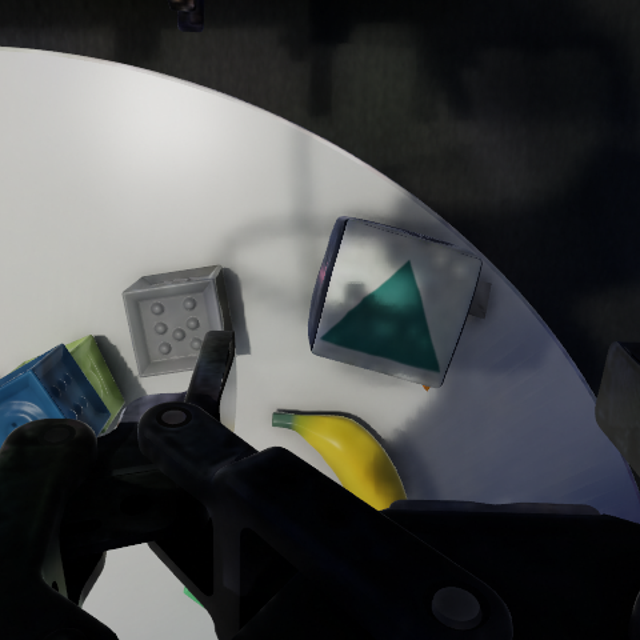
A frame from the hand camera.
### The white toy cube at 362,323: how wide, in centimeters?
8.8 cm

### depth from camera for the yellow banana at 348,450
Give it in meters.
0.435 m

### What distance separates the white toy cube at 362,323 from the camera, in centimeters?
36.7 cm

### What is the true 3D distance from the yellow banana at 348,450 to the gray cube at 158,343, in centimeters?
14.1 cm

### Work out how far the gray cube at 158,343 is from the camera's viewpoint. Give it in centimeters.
40.5 cm

